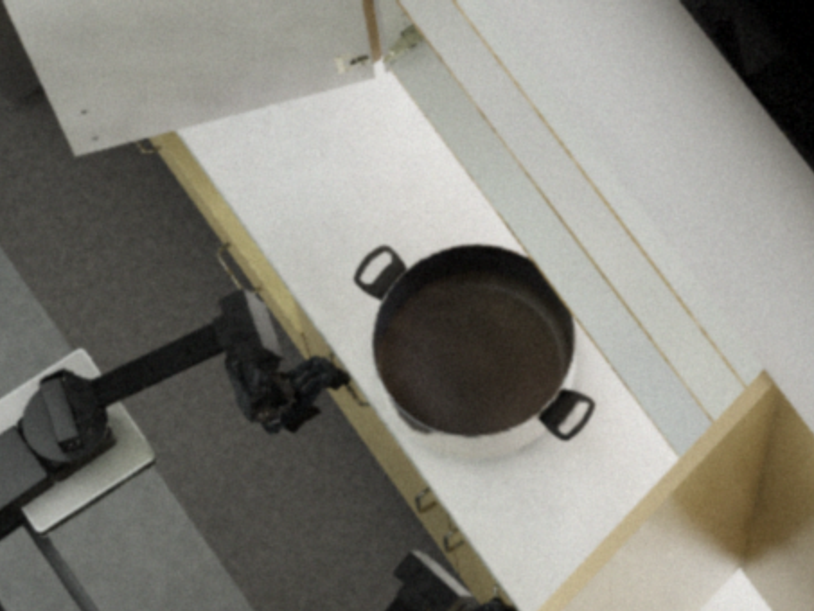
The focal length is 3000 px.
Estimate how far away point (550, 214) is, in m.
4.233
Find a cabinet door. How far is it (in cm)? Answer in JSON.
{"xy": [689, 563], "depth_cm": 368.0}
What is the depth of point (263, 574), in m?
5.367
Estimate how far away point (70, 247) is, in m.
5.557
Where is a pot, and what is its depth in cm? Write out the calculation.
Position in the image: (493, 333)
Edges: (451, 246), (501, 454)
Size in pixels = √((501 − 451)² + (454 − 246)²) = 214 px
Physical size ≈ 31.8 cm
Depth = focal length × physical size ÷ size in pixels = 3000 × 31.8 ÷ 214 = 445.8 cm
